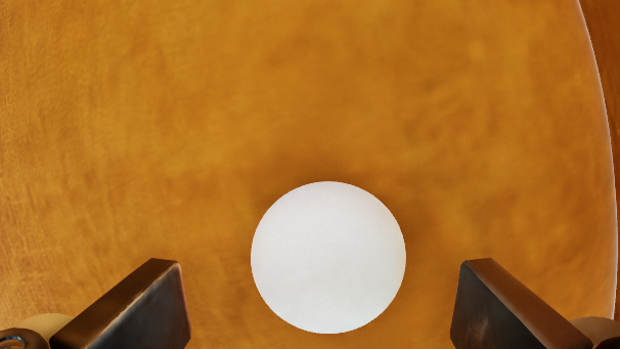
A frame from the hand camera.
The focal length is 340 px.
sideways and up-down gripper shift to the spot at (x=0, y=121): Left by 14 cm; up by 4 cm.
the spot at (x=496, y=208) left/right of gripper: Right.
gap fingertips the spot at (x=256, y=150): 4 cm.
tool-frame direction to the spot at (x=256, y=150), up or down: Up.
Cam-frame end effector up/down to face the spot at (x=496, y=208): Up.
